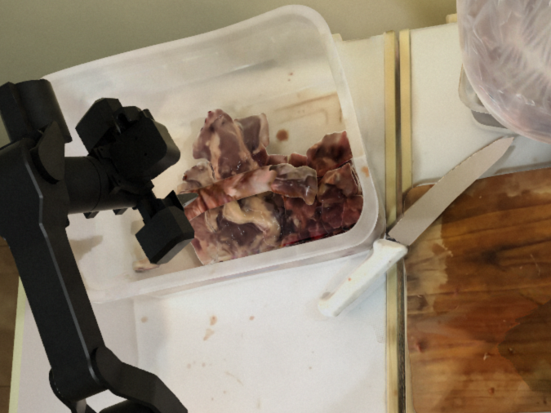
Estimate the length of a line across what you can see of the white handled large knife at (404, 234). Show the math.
Actual size ≈ 33.2 cm
Opposite edges: (322, 314), (503, 138)
Apparent size = sqrt((503 - 322)^2 + (314 - 138)^2) = 252 px
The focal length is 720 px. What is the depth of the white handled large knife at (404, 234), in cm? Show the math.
Depth = focal length * actual size / apparent size = 720 * 33.2 / 252 = 94.9 cm
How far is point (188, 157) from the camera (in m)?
1.132
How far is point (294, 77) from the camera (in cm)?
106.2
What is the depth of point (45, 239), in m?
0.618
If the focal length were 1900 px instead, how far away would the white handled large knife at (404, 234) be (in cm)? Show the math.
Depth = focal length * actual size / apparent size = 1900 * 33.2 / 252 = 250.3 cm
